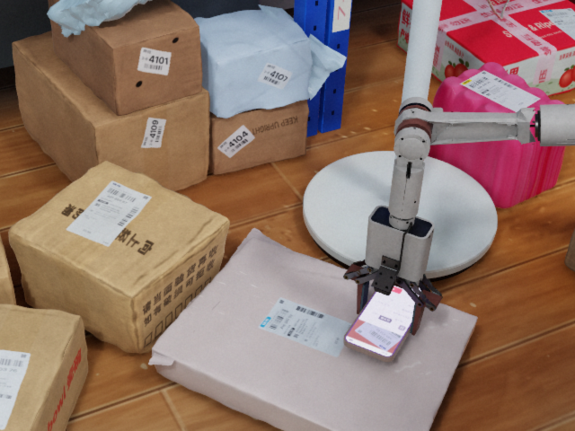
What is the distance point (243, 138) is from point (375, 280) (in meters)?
0.56

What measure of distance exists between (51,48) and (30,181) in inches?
9.85

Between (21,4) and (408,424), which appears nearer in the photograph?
(408,424)

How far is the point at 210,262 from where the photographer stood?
1564 mm

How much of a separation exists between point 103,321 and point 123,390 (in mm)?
107

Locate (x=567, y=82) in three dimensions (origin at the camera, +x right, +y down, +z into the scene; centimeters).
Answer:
(59.8, -28.5, 214.8)

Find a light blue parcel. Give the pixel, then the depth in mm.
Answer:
(298,66), 1804 mm

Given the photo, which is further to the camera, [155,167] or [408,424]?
[155,167]

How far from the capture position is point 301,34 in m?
1.80

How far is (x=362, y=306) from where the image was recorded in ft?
4.86

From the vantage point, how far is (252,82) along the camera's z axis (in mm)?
1779

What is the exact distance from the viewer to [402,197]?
4.323ft

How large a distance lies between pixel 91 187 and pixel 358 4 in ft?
3.62

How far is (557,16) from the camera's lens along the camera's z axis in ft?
7.15

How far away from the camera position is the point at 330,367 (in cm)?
143.1

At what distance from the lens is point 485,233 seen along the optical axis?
1726mm

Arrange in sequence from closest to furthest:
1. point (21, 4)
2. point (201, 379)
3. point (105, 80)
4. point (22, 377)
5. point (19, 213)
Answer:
point (22, 377) < point (201, 379) < point (105, 80) < point (19, 213) < point (21, 4)

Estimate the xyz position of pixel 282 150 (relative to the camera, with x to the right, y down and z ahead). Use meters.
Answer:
(-0.009, -0.125, 1.912)
